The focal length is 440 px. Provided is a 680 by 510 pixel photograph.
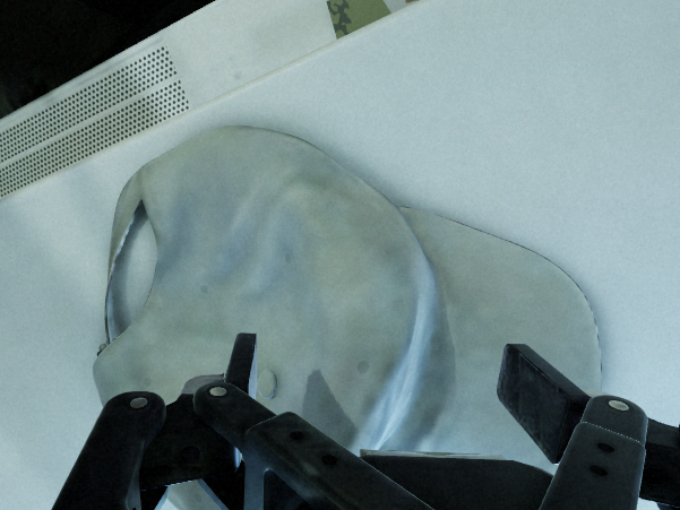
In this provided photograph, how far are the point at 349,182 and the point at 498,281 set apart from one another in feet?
0.290

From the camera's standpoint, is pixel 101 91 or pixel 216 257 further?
pixel 101 91

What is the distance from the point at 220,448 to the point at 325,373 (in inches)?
3.07

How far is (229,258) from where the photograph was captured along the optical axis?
23.6 centimetres

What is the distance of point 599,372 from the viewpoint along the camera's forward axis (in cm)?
23.1

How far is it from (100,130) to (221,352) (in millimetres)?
300

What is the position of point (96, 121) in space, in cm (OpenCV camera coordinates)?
(-23.9, -13.0, 41.0)

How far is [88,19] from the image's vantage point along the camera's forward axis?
0.874 meters

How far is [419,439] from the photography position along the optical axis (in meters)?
0.243

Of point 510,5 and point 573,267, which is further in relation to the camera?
point 573,267

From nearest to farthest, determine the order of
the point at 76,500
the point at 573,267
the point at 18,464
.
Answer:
1. the point at 76,500
2. the point at 573,267
3. the point at 18,464

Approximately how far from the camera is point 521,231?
231 mm

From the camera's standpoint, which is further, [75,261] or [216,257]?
[75,261]

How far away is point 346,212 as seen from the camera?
7.35 inches

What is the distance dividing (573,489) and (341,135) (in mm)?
184

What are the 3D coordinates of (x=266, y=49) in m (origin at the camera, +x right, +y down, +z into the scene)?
(-0.066, -0.174, 0.381)

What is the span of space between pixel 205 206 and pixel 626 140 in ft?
0.649

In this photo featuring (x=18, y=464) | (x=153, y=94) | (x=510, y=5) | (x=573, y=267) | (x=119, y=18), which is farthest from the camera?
(x=119, y=18)

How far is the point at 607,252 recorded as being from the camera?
230mm

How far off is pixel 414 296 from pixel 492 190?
0.077 m

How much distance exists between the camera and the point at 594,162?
22.2 cm

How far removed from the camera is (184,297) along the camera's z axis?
0.819 ft

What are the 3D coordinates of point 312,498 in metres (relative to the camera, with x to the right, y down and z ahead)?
(-0.005, 0.042, 0.074)
